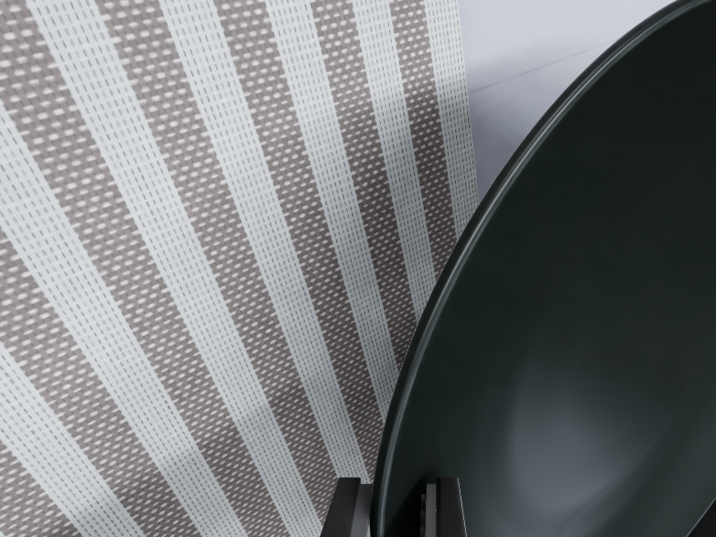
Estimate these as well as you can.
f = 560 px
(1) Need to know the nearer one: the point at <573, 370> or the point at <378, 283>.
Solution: The point at <573, 370>
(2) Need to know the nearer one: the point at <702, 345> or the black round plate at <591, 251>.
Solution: The black round plate at <591, 251>
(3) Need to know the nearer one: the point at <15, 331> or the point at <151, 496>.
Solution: The point at <15, 331>
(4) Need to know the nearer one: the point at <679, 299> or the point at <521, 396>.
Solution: The point at <521, 396>
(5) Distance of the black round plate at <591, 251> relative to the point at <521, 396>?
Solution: 0.04m
